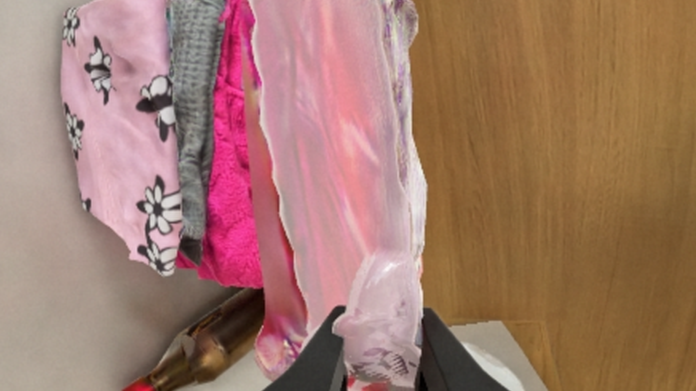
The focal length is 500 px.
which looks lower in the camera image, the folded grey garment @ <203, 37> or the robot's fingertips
the robot's fingertips
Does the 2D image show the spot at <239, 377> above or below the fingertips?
below
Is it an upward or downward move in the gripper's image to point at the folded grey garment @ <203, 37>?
up
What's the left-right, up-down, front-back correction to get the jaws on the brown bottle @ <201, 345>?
left by 161 mm, down by 252 mm, forward by 231 mm
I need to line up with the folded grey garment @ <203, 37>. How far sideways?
left by 98 mm
